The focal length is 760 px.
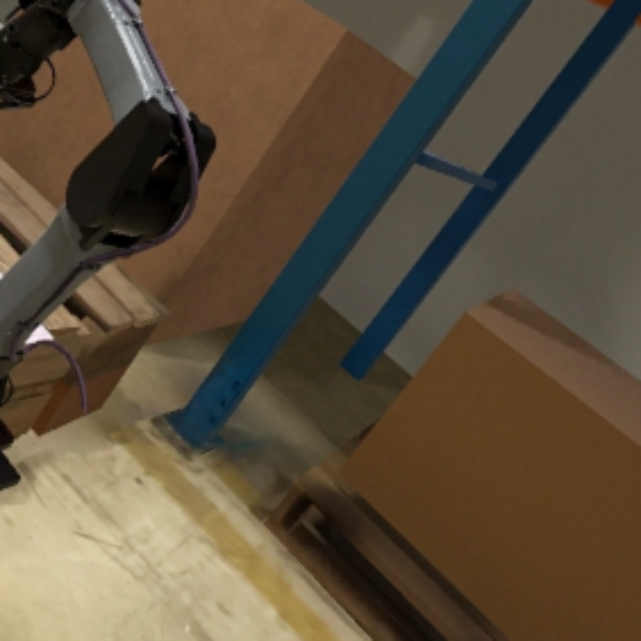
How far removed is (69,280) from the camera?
0.69 meters

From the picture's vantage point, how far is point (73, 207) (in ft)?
2.12

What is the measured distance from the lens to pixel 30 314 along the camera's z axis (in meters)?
0.72

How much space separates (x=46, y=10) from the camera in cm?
73.0

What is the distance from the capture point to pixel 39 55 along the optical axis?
764 mm

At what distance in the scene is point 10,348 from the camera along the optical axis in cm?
74.1

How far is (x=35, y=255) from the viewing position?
701 mm

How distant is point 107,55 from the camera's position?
672mm
